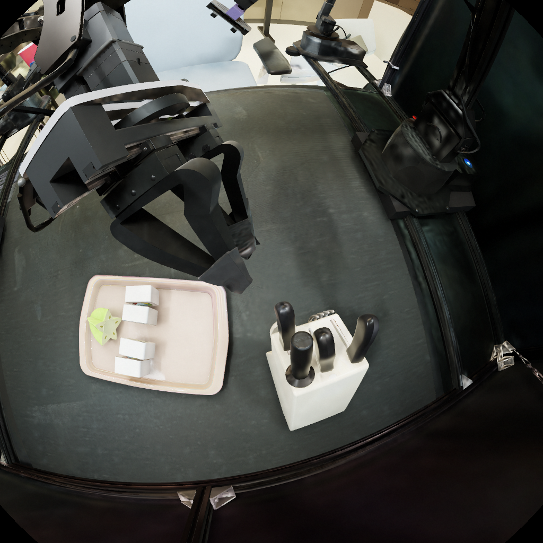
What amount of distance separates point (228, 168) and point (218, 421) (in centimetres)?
29.9

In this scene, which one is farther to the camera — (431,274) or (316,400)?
(431,274)

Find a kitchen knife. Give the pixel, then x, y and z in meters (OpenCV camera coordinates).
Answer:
[324, 361], at (0.039, 0.066, 0.169)

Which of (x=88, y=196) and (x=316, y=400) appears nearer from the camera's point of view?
(x=316, y=400)

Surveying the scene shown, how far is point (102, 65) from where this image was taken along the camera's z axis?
7.3 cm

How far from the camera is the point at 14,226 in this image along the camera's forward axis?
31.4cm

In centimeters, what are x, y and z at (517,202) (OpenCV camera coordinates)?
(45.7, -12.7, 28.1)

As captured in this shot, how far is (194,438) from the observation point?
0.27 m

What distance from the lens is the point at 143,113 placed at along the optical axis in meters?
0.07

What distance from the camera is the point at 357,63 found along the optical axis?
1.764ft

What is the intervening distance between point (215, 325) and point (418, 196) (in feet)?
1.30

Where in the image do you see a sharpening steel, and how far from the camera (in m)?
(301,378), 0.175 m

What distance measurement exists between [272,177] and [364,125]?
0.26m

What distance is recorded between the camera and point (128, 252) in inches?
13.01

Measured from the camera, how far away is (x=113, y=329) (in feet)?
0.93

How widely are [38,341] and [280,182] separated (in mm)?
496

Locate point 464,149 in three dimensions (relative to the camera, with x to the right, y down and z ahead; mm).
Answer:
(296, -187, 264)

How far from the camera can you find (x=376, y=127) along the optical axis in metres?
0.48

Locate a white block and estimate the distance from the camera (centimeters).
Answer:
(138, 347), 25.8 centimeters
